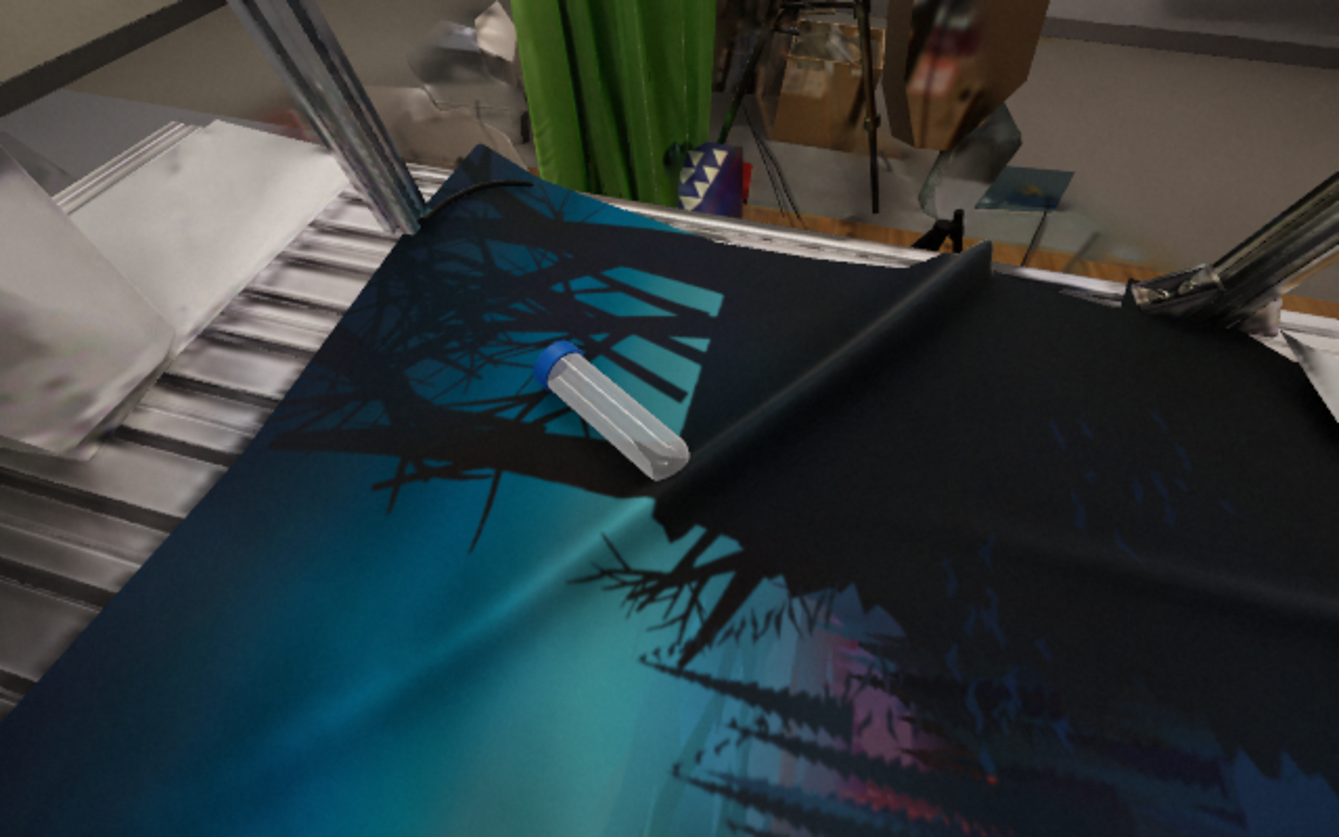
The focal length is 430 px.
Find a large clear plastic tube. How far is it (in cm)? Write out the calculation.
Pixel: (649, 457)
Endpoints: (557, 362), (679, 470)
Size in the image = √((679 − 557)² + (470 − 362)²) = 163 px
Real size ≈ 9.6 cm
Depth = focal length × real size ÷ size in the image = 430 × 9.6 ÷ 163 = 25.3 cm
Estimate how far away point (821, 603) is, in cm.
21.8
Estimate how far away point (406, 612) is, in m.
0.21
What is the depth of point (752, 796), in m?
0.18
